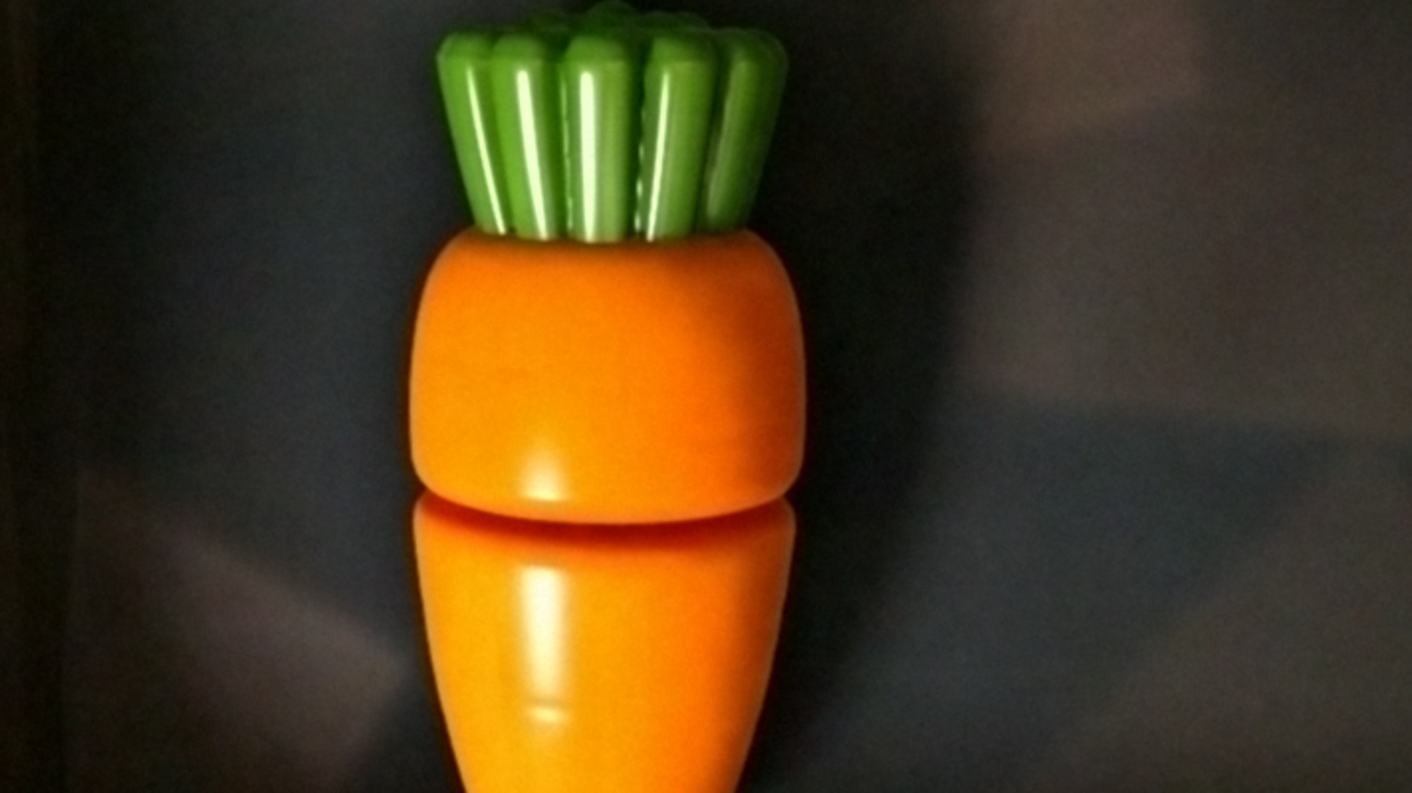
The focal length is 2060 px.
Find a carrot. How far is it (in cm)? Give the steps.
Pixel: (586, 177)
Edge pixels: (418, 472), (798, 472)
Size in pixels = 798 - 418 = 380 px
Physical size ≈ 3.5 cm
Depth = focal length · physical size / size in pixels = 2060 · 3.5 / 380 = 19.0 cm
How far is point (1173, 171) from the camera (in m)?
0.211
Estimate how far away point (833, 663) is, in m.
0.222
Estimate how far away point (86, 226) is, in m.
0.210
